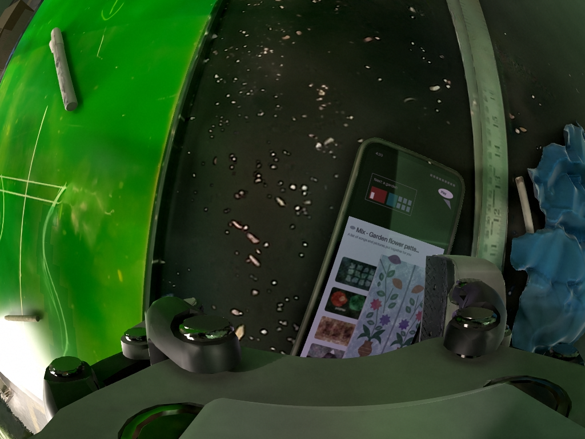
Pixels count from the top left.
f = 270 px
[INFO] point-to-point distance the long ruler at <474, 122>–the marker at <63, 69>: 13.5 inches
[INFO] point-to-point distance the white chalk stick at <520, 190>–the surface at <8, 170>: 18.1 inches
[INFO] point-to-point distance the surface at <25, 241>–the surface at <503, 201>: 15.5 inches
